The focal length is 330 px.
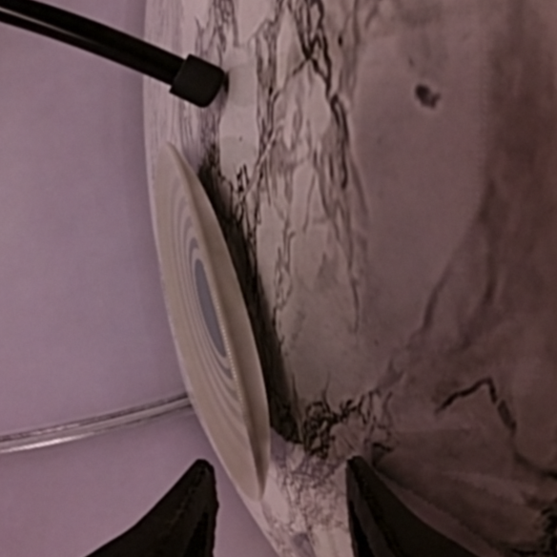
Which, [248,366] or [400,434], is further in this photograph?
[248,366]

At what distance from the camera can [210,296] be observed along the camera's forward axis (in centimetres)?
17.9

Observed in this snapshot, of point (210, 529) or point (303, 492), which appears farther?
point (303, 492)

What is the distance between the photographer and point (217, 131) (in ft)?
0.442

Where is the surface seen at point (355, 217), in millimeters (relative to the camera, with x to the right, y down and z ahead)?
(17, -13, 70)

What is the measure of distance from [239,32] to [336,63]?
62mm

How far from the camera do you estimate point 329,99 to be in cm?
6.7

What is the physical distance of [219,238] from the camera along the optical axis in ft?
0.390

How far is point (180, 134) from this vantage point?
7.81 inches

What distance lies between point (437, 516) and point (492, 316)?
0.061 m

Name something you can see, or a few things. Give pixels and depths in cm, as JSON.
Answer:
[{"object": "round plate", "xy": [243, 402], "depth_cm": 10.0}, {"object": "black music stand", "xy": [197, 89], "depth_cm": 10.7}]

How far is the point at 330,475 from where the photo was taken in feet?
0.376

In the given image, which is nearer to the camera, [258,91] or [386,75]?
[386,75]

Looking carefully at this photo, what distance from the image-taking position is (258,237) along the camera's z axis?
0.390 feet

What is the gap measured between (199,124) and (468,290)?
0.155 meters

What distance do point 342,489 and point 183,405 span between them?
1.841ft

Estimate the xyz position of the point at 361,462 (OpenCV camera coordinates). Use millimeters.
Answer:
(22, 52, 81)

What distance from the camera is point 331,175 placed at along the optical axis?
0.243 feet
